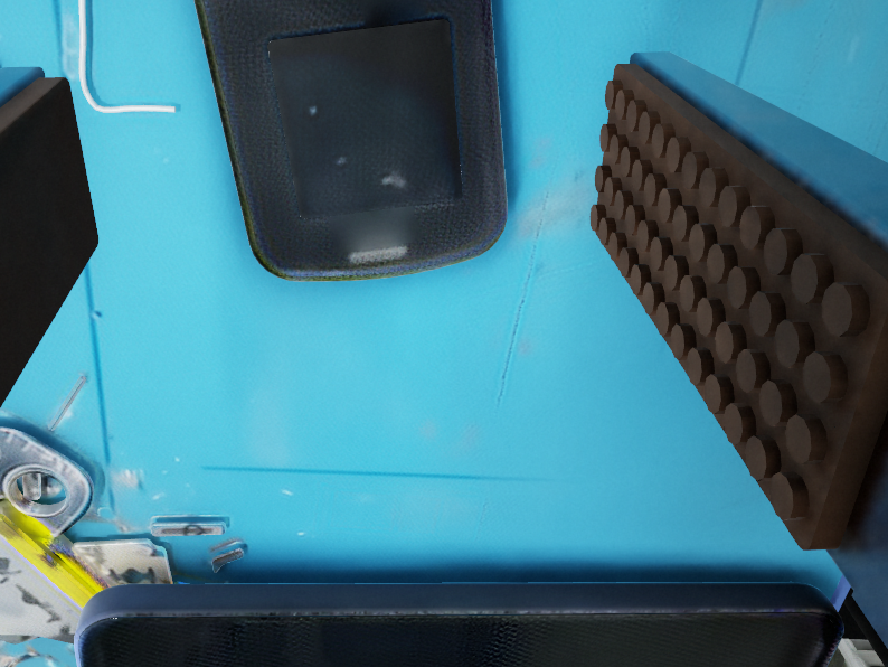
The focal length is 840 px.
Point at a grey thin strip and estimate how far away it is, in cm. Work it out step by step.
Position in the image: (202, 528)
Edges: (151, 529), (225, 527)
Span in pixels = √((225 - 151)² + (529 - 527)²) = 74 px
Real span ≈ 1.7 cm
Depth = focal length · real span / span in pixels = 840 · 1.7 / 74 = 19.3 cm
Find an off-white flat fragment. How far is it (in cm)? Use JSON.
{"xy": [16, 570], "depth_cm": 18.5}
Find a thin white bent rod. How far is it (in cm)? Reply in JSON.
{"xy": [82, 16], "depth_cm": 13.4}
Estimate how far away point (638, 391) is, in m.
0.176
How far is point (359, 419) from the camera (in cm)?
17.8
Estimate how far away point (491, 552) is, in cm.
19.8
